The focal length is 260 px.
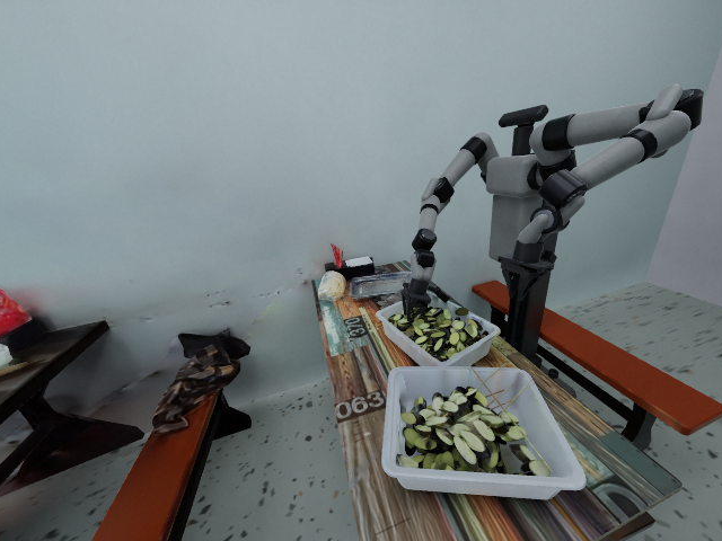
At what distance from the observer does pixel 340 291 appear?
1.172 metres

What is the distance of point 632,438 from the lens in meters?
0.991

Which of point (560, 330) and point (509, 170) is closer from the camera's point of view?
point (509, 170)

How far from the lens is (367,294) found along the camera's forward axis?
1135mm

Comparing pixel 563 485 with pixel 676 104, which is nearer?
pixel 563 485

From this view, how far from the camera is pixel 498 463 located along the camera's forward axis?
0.488m

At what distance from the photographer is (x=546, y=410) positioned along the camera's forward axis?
486mm

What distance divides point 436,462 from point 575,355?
0.990 m

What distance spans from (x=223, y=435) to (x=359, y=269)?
112.2 cm

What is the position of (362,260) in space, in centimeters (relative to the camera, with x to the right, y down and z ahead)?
(1.1, -4.9, 137.7)

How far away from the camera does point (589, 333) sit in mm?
1177

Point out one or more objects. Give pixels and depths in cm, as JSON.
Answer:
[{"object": "brown plaid cloth", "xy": [214, 360], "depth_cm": 122.7}, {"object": "eggplant slices", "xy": [437, 450], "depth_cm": 49.6}, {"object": "steel tray", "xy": [387, 286], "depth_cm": 121.2}, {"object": "bench", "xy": [627, 378], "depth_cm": 93.9}, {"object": "white tub", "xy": [390, 333], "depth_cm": 84.5}]

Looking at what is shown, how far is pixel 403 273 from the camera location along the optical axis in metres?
1.303

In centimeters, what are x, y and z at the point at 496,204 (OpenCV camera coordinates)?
(53.7, -25.9, 100.8)

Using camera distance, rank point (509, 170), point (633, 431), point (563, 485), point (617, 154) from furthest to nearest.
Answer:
point (633, 431), point (509, 170), point (617, 154), point (563, 485)

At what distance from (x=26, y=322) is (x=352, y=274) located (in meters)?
1.374

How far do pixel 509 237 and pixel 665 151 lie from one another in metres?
0.501

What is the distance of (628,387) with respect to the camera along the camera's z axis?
905mm
